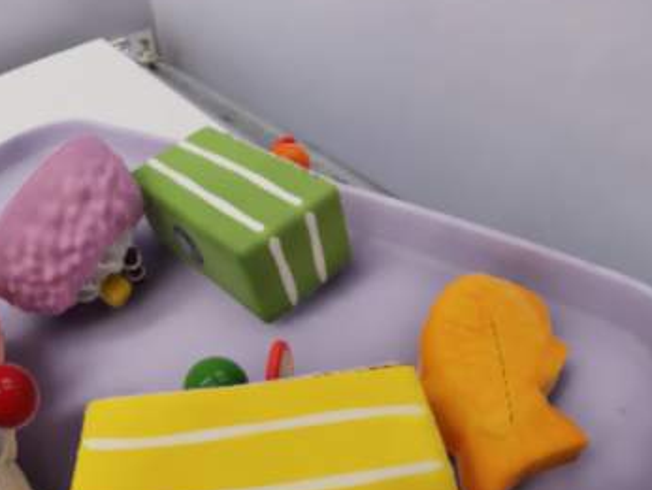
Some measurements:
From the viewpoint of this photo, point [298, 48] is 12 in away.
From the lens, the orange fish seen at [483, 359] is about 4 in away.
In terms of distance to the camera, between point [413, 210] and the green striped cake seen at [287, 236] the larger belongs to point [413, 210].
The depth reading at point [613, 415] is 4 in.
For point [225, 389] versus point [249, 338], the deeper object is point [249, 338].
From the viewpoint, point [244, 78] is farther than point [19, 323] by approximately 10 in.
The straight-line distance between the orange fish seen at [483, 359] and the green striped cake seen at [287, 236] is 2 in.
